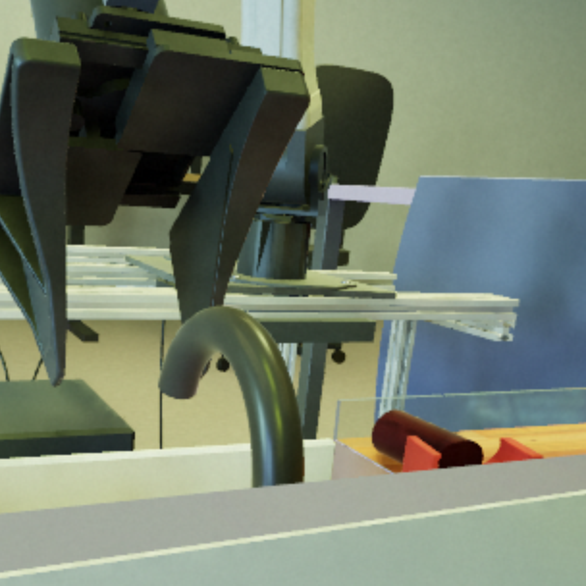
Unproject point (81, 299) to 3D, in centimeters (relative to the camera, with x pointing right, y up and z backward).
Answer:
(-16.0, -0.5, -58.4)

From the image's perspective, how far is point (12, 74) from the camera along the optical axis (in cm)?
25.4

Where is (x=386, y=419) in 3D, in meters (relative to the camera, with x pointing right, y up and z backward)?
(0.053, -0.073, -0.457)

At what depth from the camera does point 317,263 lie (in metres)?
1.678

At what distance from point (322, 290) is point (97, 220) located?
0.350 m

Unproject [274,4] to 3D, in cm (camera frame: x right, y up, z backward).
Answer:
(-1.7, 20.9, -61.9)

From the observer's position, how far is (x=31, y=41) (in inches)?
10.03

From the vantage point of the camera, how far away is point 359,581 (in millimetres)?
128

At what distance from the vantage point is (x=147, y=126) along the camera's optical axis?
0.310m

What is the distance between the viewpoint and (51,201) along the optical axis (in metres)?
0.281

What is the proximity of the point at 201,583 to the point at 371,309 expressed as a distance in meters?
0.615

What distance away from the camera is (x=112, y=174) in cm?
32.8

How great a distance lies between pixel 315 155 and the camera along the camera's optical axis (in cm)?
66.8

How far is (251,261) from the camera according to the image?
0.695 metres

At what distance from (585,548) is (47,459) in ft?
1.018
